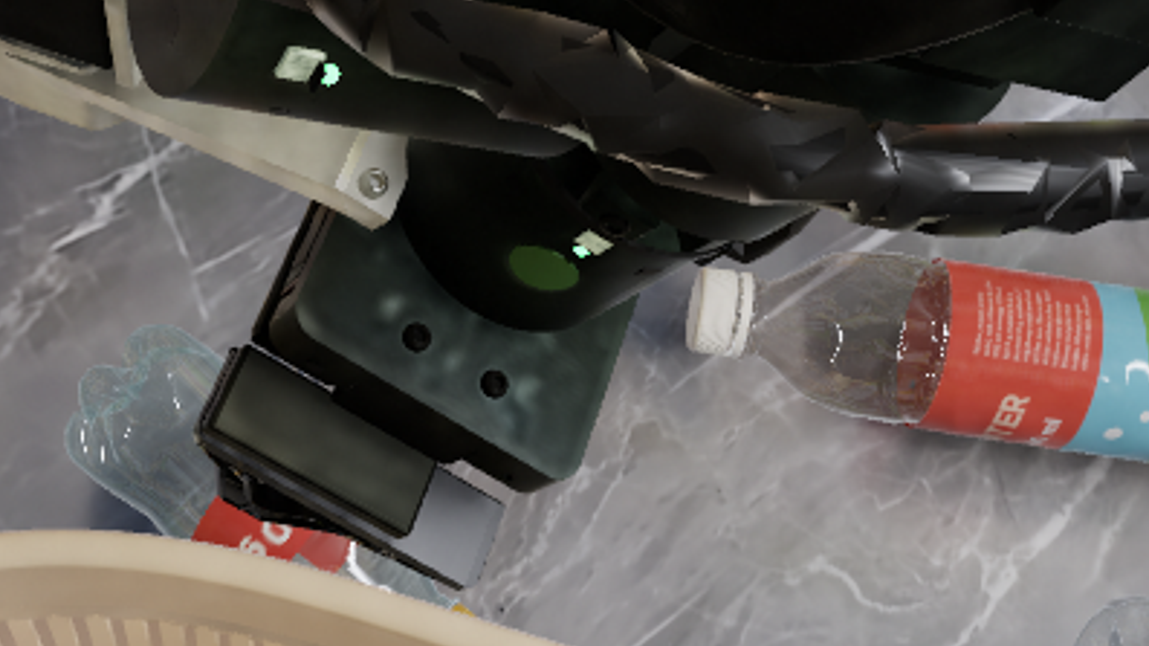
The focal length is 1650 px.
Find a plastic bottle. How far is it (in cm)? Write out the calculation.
Position in the image: (1052, 334)
Edges: (1005, 442), (1031, 272)
Size in pixels = sqrt((1031 - 1005)^2 + (442 - 272)^2) = 172 px
Real size: about 6.0 cm
Distance from the camera = focal length * real size / size in pixels = 1650 * 6.0 / 172 = 57.6 cm
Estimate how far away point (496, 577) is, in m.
0.56
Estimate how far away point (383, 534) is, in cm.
32.7
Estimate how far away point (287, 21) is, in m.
0.20
